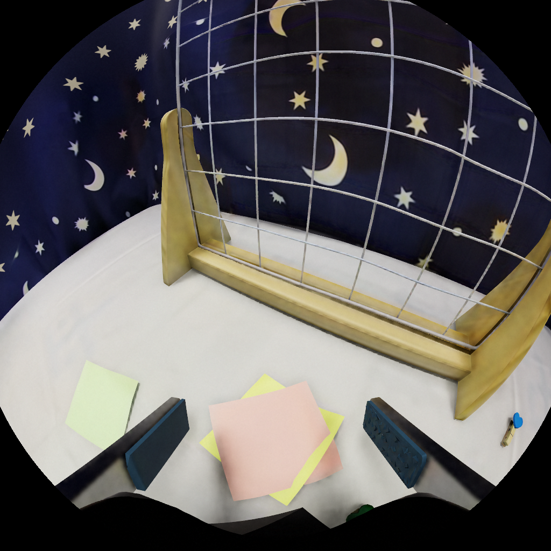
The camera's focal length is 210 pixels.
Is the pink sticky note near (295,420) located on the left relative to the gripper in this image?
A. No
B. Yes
A.
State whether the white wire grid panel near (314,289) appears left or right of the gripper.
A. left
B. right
B.
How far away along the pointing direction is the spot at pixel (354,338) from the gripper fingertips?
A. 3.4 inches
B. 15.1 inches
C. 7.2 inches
A.
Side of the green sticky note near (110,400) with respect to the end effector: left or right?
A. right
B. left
B.
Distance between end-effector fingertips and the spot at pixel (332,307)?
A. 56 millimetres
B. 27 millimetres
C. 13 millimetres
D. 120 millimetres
D.
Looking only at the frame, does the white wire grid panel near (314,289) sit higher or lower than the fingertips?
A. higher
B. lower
A.
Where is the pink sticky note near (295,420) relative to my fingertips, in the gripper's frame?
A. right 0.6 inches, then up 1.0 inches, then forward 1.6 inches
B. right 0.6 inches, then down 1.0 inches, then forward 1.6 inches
B.
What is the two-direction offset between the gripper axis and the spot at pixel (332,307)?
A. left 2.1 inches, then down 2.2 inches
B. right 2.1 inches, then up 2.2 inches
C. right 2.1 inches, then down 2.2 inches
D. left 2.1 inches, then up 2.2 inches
B.
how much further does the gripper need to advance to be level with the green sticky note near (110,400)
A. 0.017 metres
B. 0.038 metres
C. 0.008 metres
B.
